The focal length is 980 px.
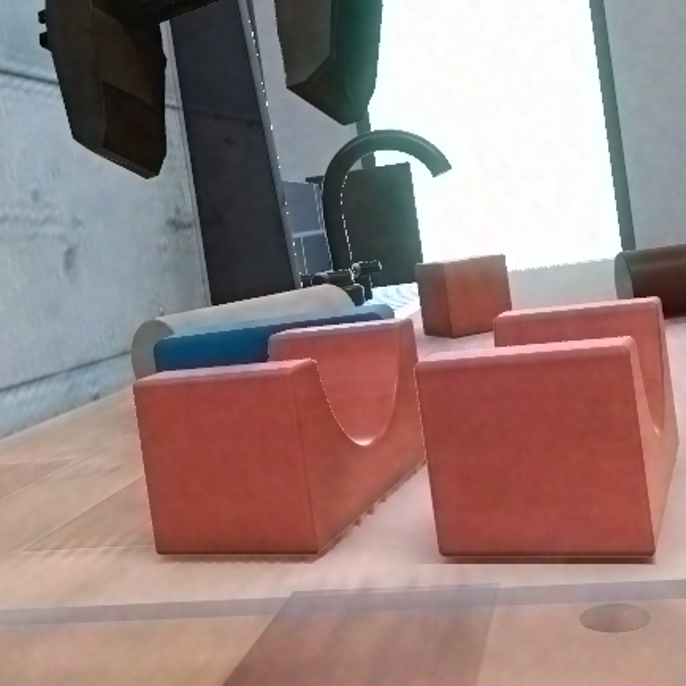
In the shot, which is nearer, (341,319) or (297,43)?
(297,43)

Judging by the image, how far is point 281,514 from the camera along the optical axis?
0.153 m

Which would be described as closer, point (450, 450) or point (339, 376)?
point (450, 450)

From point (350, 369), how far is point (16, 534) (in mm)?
72

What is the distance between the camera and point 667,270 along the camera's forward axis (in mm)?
349

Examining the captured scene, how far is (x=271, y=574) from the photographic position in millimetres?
149

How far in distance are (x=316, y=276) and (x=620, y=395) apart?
46.7cm

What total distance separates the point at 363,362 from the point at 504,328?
2.9 cm

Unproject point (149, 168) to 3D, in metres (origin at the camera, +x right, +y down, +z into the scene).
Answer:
(-0.047, -0.042, 0.234)

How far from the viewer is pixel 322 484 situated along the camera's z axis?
0.155m

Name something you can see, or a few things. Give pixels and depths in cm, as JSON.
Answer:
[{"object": "red cube", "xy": [468, 293], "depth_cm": 39.5}, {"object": "red arch block", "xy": [278, 476], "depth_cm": 15.2}]

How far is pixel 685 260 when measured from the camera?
34.9cm

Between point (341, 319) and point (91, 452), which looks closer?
point (341, 319)

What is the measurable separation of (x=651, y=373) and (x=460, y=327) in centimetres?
22.4

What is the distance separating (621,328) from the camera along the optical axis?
176 millimetres

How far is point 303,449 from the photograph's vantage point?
15.0cm

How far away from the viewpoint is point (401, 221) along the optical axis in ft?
2.642

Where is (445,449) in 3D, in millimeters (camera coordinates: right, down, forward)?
(15, 15, 140)
